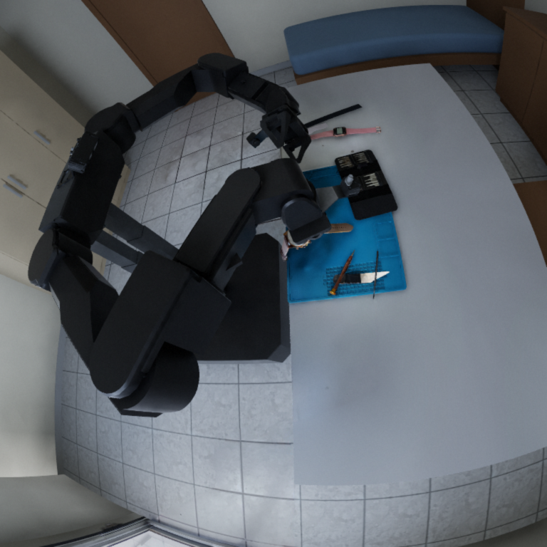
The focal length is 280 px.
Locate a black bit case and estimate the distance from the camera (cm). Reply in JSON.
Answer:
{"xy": [379, 200], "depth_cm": 60.3}

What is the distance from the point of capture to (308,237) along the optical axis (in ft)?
1.45

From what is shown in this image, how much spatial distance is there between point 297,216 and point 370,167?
14.72 inches

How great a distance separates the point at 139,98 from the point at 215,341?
102.7 centimetres

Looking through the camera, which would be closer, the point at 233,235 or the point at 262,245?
the point at 233,235

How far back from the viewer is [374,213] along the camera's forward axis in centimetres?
59.7

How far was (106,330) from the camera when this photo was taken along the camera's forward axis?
0.885 ft

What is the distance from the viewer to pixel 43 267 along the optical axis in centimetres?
39.7

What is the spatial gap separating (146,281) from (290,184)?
0.21 meters

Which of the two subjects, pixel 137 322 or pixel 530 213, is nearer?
pixel 137 322

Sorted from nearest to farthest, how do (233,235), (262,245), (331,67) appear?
(233,235) < (262,245) < (331,67)

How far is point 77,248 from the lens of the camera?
1.548 ft

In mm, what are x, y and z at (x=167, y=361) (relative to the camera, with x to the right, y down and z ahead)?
(-112, 93, 276)

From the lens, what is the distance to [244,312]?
125.9 centimetres

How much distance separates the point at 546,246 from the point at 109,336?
4.173 ft

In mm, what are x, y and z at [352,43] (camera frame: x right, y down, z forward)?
(555, -1620, 1476)

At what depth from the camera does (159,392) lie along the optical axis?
260 millimetres

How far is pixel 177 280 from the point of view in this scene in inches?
10.50
